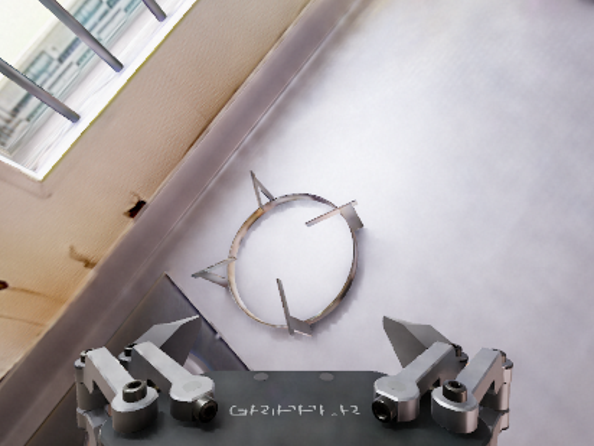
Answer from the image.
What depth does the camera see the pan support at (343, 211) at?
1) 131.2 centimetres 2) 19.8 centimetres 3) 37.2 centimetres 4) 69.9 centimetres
3) 37.2 centimetres
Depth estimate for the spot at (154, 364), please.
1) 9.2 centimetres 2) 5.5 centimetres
1) 9.2 centimetres
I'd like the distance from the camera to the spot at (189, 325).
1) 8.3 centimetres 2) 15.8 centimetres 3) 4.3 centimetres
2) 15.8 centimetres
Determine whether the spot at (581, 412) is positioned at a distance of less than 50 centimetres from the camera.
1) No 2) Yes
2) Yes
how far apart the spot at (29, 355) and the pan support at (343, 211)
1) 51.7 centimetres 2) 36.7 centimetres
1) 51.7 centimetres
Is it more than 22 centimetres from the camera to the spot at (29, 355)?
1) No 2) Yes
2) Yes
